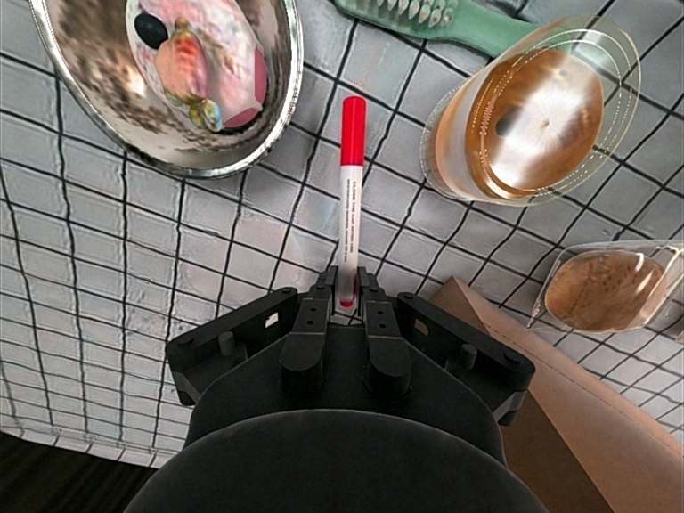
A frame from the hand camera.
the bread bun near (x=633, y=289) distance to camera: 15.4 centimetres
lens-to-spot at (x=240, y=231) distance: 18.7 centimetres
lens-to-pink cake near (x=210, y=43) distance: 10.4 centimetres
the round food container near (x=535, y=95) distance from lens: 9.6 centimetres
the spot at (x=99, y=291) depth value: 21.2 centimetres
farther from viewpoint the spot at (x=305, y=140) vs the spot at (x=680, y=383): the spot at (x=680, y=383)
the spot at (x=151, y=309) observed depth: 22.1 centimetres
closer one (the spot at (x=67, y=51), the spot at (x=71, y=234)): the spot at (x=67, y=51)
